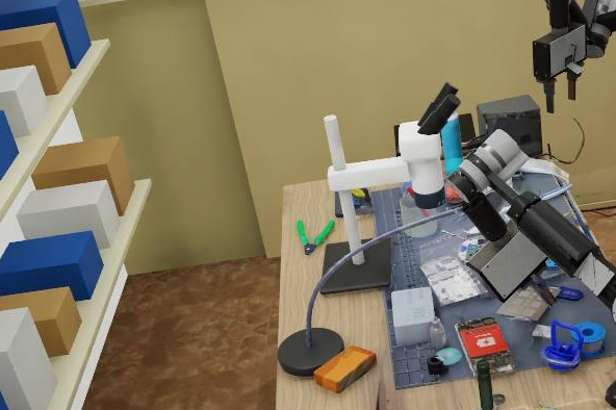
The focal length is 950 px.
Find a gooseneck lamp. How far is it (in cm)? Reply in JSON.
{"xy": [302, 360], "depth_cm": 163.6}
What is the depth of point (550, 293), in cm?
163.9
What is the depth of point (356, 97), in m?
3.13
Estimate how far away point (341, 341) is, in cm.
166.8
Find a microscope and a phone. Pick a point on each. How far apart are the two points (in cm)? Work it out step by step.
Microscope: at (422, 155), depth ≈ 173.0 cm
Phone: at (476, 347), depth ≈ 161.5 cm
Offset in the image plane ≈ 34.7 cm
Depth offset = 173.0 − 161.5 = 11.5 cm
Total distance = √(offset in the image plane² + depth offset²) = √(34.7² + 11.5²) = 36.6 cm
